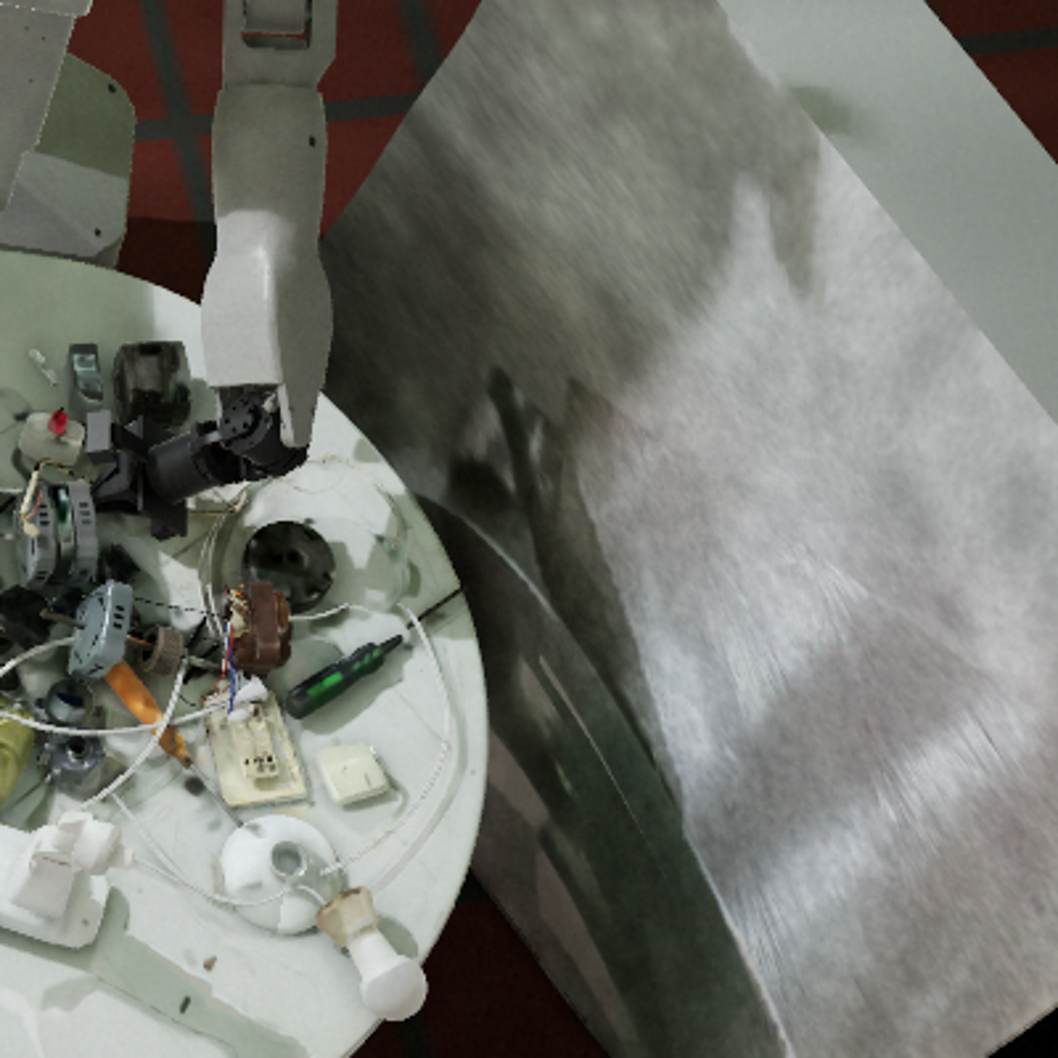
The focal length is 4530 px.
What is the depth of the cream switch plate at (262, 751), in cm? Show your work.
True size ≈ 7.6 cm
Edge pixels: (214, 768), (290, 742)
Size in the image = √((290 − 214)² + (768 − 742)²) = 80 px
Distance from the camera = focal length × true size / size in the image = 4530 × 7.6 / 80 = 430.4 cm
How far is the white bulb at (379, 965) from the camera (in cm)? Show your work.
True size ≈ 12.7 cm
Edge pixels: (337, 896), (411, 1015)
Size in the image = √((411 − 337)² + (1015 − 896)²) = 140 px
Distance from the camera = focal length × true size / size in the image = 4530 × 12.7 / 140 = 410.9 cm
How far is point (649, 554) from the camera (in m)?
4.372
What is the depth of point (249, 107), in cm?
414.4
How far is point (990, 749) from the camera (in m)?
4.077
